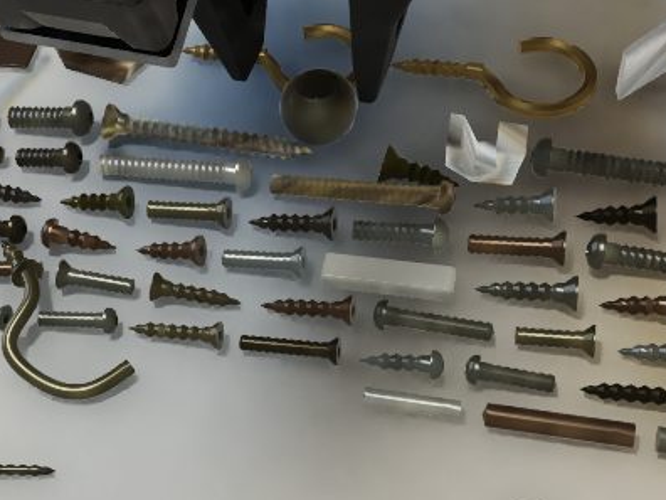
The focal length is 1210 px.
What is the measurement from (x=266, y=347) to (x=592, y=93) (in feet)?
0.330

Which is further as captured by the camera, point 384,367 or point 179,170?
point 179,170

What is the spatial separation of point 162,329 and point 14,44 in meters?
0.105

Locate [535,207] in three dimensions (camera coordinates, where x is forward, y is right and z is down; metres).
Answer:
(0.262, 0.042, -0.009)

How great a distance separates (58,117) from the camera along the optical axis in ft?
0.927

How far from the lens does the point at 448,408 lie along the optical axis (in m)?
0.232

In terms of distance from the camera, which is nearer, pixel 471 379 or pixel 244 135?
pixel 471 379

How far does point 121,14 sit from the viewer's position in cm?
13.9

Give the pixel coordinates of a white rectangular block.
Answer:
(391, 281)

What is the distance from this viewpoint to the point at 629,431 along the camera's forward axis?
227mm

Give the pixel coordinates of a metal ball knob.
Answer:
[322,96]

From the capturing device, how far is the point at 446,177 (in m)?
0.271

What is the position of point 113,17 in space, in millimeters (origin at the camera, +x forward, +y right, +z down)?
(140, -26, -27)

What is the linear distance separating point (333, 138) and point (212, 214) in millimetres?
35

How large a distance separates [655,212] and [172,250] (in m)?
0.099

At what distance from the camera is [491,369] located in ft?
0.776

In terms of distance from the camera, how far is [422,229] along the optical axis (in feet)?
0.845

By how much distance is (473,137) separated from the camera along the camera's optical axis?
27.5 centimetres

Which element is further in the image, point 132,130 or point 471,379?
point 132,130
